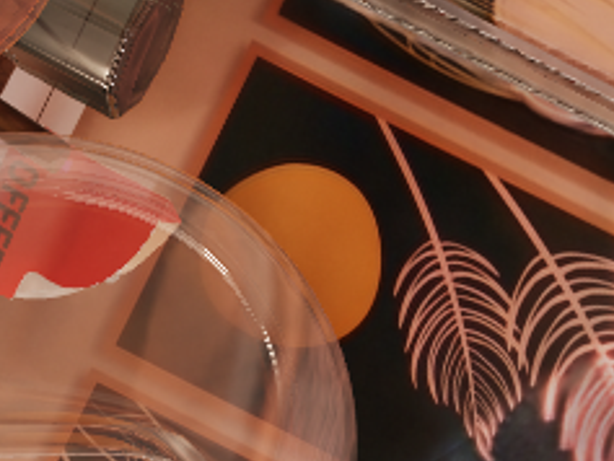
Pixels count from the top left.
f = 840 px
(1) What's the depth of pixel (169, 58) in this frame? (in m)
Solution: 0.817 m
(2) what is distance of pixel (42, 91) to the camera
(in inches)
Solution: 24.8 in
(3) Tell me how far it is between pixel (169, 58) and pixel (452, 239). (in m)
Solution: 0.322 m
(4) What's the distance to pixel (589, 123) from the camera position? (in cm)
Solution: 81.2 cm
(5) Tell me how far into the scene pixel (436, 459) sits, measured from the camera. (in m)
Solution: 0.808 m
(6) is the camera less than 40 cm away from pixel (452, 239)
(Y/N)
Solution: N
